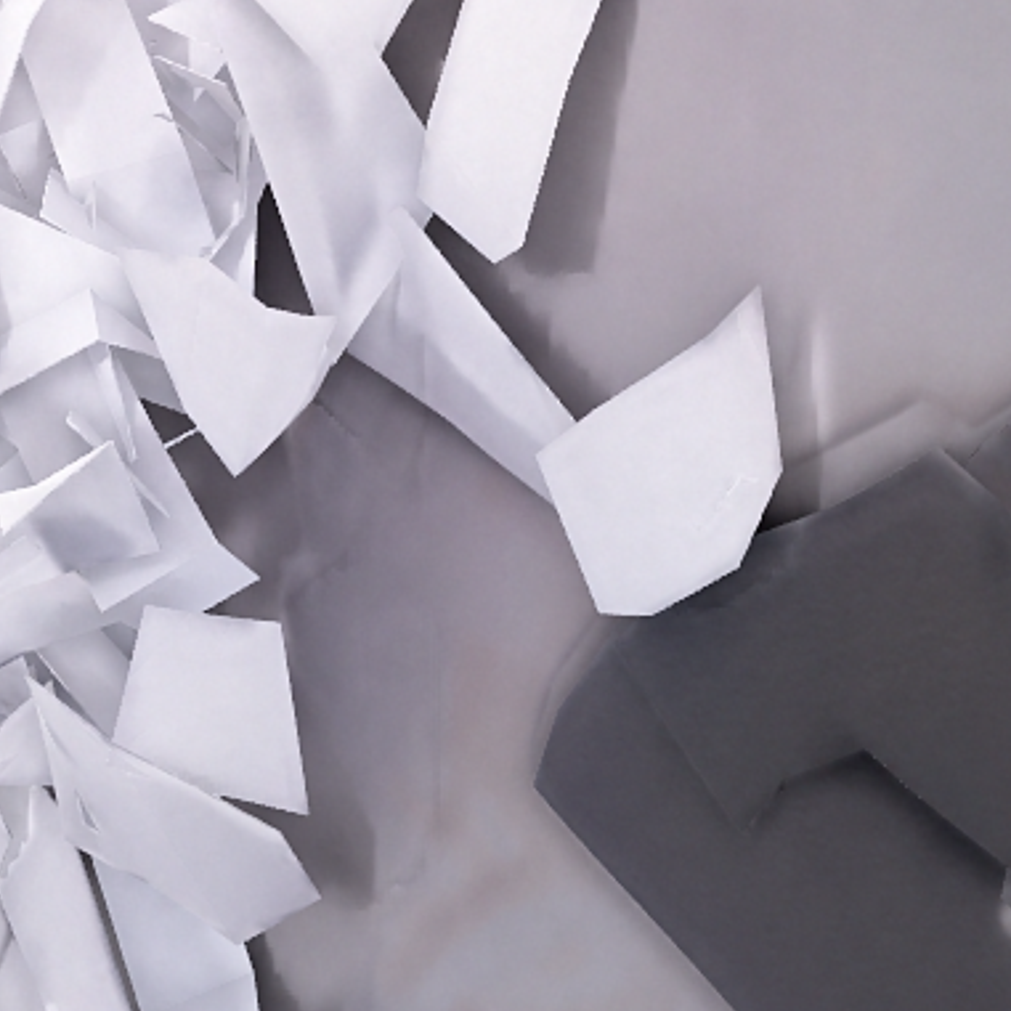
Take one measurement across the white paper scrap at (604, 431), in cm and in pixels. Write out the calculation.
True span ≈ 14.7 cm
Endpoints: (395, 384), (780, 472)
Span in the image = √((780 - 395)² + (472 - 384)²) = 395 px
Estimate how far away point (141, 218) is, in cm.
32.9
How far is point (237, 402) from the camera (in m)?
0.276
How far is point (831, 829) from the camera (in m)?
0.274
